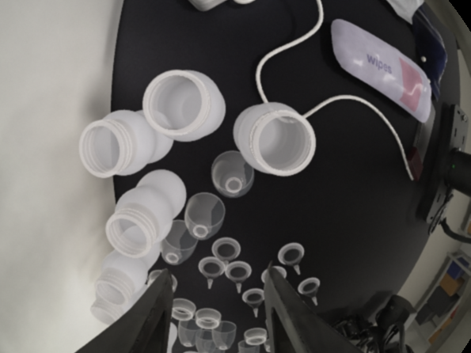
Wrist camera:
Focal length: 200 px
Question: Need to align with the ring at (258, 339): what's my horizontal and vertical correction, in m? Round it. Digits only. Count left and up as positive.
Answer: -0.08, -0.33

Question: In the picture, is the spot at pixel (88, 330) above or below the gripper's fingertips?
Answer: below

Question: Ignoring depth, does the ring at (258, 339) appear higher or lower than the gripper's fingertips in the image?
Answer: lower

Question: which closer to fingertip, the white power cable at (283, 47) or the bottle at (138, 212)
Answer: bottle

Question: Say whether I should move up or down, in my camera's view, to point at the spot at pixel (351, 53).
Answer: up

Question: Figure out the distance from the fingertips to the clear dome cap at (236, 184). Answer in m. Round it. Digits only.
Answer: 0.09

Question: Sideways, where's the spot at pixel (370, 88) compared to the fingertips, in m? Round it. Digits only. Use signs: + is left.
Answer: -0.18

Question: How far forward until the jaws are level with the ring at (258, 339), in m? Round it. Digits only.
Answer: 0.07

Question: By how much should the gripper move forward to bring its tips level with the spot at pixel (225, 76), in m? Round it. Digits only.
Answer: 0.15

